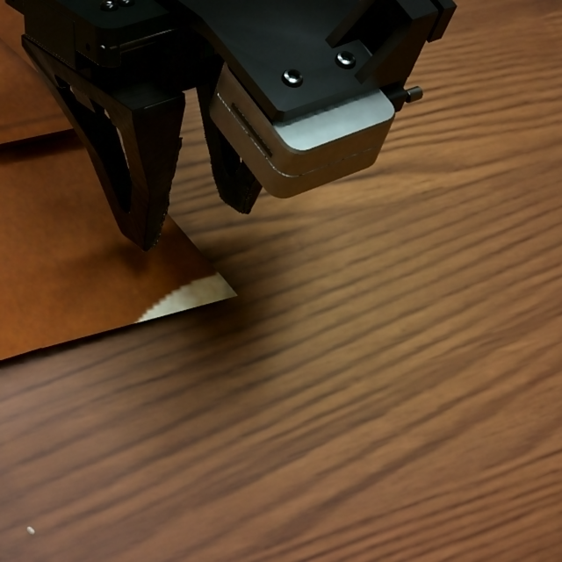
The depth of point (132, 178) is 63.2 cm.
The z-distance from the camera to point (306, 140) is 55.2 cm.
distance from point (132, 178) to point (255, 411) is roughly 9.7 cm
The vector from point (250, 467) to point (306, 140) has a length of 14.7 cm.
The distance from the camera to point (250, 467) is 65.3 cm.
